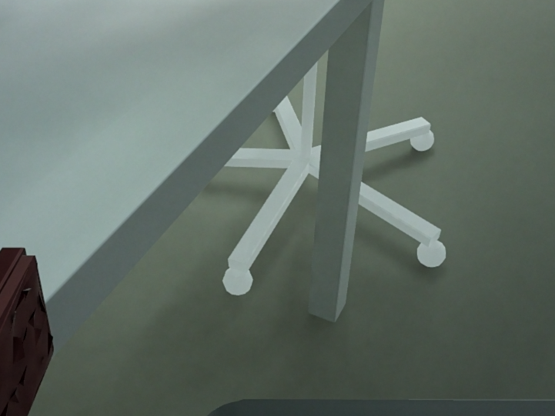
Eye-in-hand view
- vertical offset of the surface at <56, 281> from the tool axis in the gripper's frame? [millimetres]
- 58 millimetres down
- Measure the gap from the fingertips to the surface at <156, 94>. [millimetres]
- 214 millimetres
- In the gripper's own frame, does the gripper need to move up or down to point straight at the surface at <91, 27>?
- down
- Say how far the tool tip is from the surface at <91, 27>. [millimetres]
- 282 millimetres
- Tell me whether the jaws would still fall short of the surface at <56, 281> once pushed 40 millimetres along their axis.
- yes
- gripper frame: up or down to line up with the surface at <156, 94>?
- down
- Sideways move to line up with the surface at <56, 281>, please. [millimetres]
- 78 millimetres to the left
